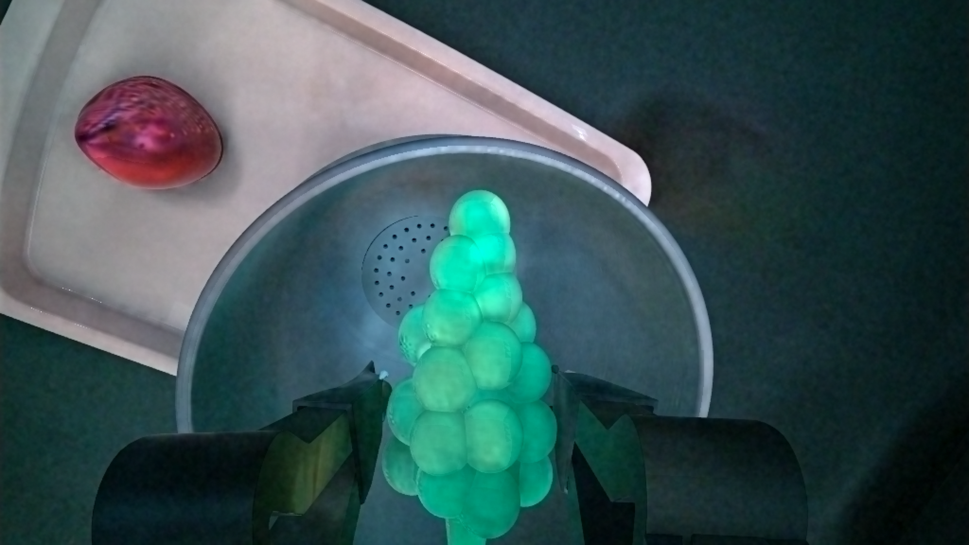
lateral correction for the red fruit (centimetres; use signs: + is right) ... -9.6
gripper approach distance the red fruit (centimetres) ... 4.2
